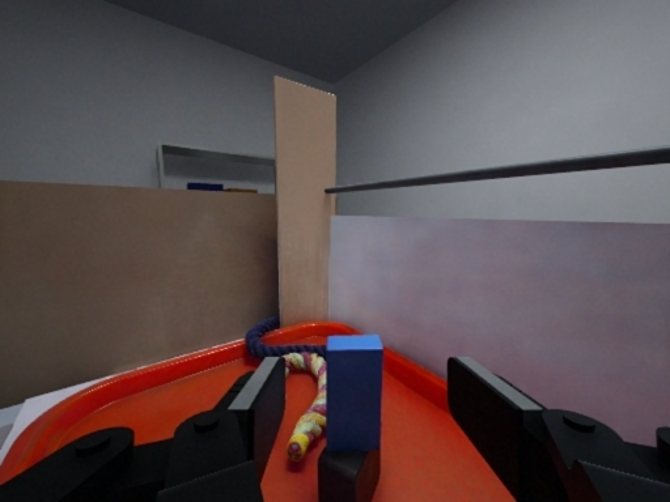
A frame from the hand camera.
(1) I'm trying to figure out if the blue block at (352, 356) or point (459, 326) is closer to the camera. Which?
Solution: the blue block at (352, 356)
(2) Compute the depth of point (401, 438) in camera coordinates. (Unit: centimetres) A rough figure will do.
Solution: 20 cm
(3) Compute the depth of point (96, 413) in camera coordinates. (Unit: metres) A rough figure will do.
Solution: 0.22 m
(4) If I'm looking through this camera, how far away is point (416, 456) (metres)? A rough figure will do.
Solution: 0.18 m
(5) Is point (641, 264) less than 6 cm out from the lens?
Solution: no
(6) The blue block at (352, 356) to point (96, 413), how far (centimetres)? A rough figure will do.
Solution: 25 cm
